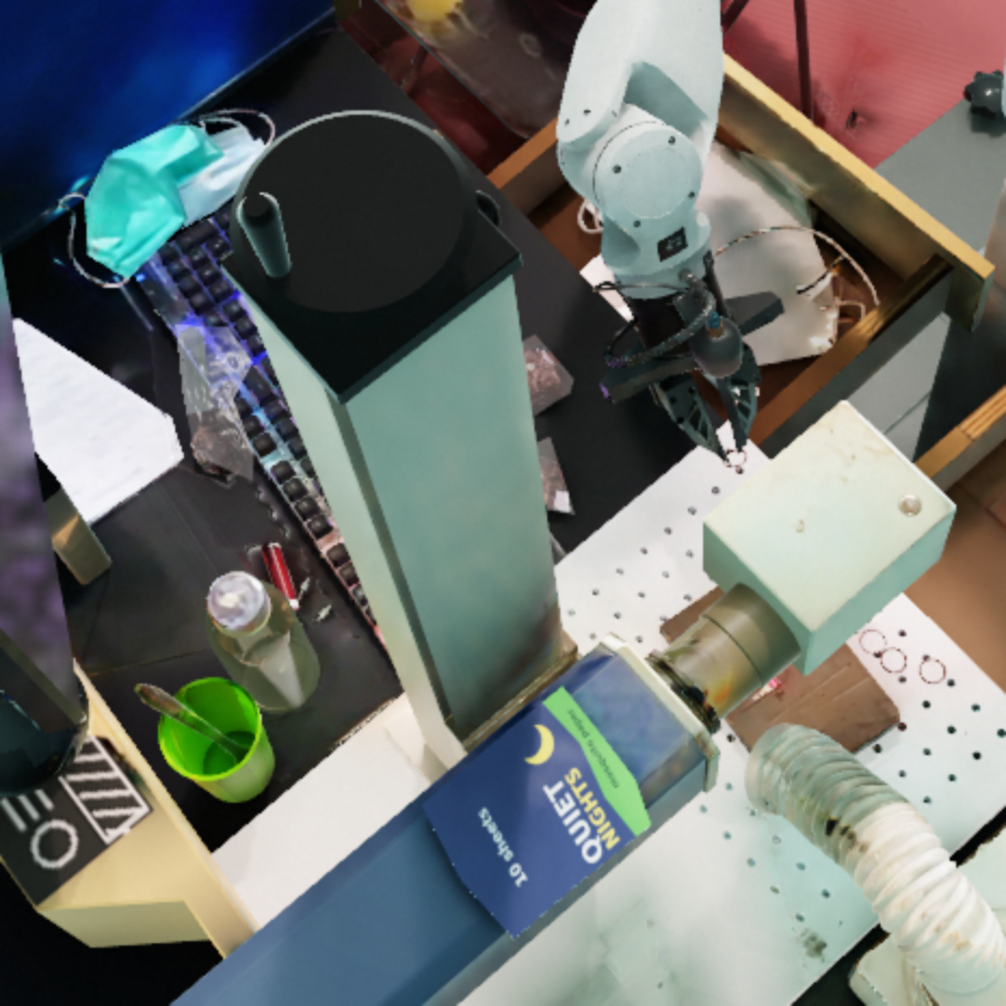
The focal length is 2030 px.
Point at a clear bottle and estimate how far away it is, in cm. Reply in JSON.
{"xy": [295, 669], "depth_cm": 149.8}
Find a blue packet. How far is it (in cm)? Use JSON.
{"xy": [509, 814], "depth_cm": 116.9}
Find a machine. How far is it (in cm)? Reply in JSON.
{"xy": [422, 472], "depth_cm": 93.3}
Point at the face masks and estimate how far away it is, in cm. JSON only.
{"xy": [152, 208], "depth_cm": 173.4}
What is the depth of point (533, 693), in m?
1.323
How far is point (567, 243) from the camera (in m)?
1.928
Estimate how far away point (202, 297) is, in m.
1.710
